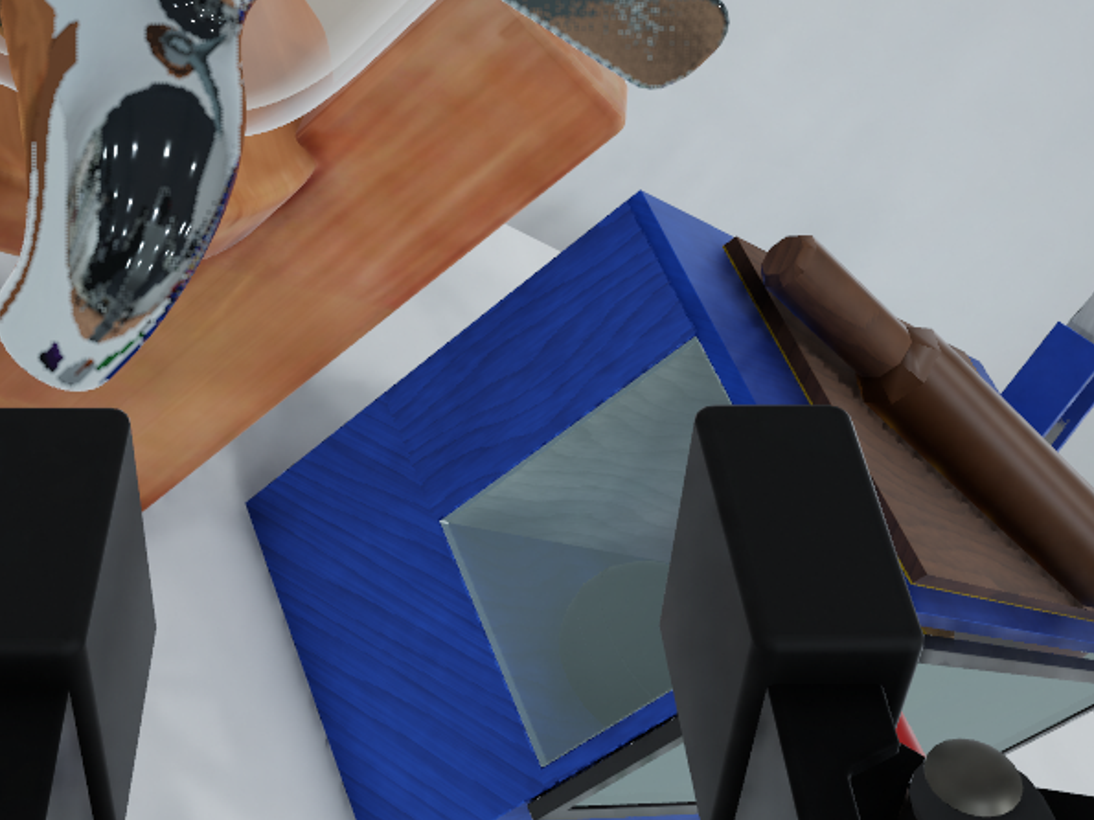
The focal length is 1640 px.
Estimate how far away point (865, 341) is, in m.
0.31
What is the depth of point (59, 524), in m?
0.08
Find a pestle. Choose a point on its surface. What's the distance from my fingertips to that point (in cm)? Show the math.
Where the fingertips would meet: at (408, 552), depth ≈ 9.4 cm
Pestle: at (969, 458), depth ≈ 32.7 cm
Forward = object depth - fingertip depth = 32.7 - 9.4 = 23.3 cm
Right of the fingertips ≈ 11.7 cm
Down from the fingertips ≈ 0.2 cm
Distance = √(forward² + right² + down²) = √(23.3² + 11.7² + 0.2²) = 26.1 cm
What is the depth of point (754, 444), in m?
0.09
